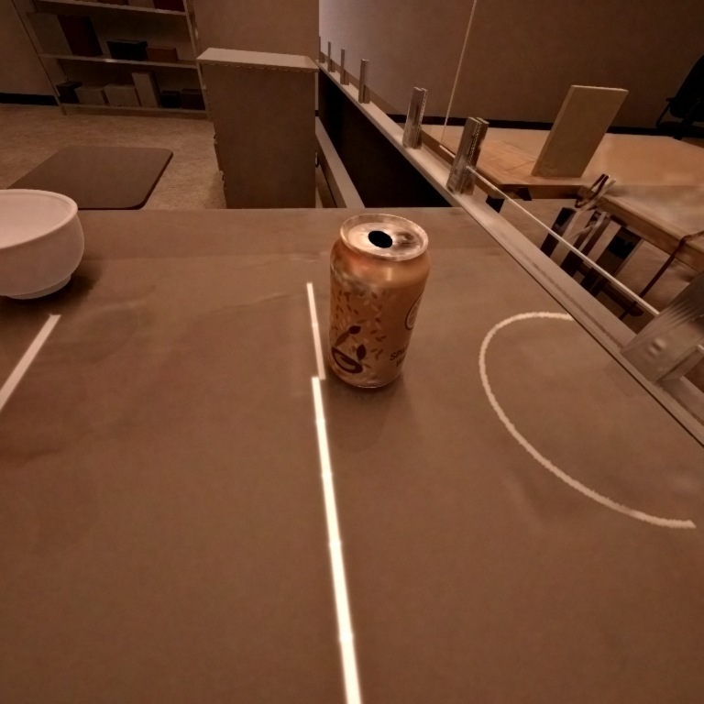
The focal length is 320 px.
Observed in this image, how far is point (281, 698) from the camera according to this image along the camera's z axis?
0.14m

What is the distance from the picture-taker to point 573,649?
16.1cm

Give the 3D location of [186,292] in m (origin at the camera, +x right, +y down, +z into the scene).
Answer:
(-0.173, -0.062, 0.330)

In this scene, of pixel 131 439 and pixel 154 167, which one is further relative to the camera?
pixel 154 167

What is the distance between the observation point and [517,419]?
0.25 metres

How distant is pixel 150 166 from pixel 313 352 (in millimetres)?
1248

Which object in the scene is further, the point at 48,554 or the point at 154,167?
the point at 154,167

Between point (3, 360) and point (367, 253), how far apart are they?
306 millimetres

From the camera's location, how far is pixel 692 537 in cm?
20.3

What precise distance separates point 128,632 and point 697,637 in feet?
0.96

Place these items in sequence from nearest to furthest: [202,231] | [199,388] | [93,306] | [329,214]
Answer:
1. [199,388]
2. [93,306]
3. [202,231]
4. [329,214]

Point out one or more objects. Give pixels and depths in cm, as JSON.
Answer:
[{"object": "orange patterned can", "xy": [360, 326], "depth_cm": 20.8}]

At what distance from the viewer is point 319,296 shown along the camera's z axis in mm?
344

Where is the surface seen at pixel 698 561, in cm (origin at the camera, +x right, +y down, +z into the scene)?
(21.2, 12.8, 19.3)

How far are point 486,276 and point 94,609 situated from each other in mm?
443

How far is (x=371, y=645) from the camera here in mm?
156

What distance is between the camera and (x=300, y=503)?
19.8cm

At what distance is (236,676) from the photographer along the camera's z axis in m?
0.14
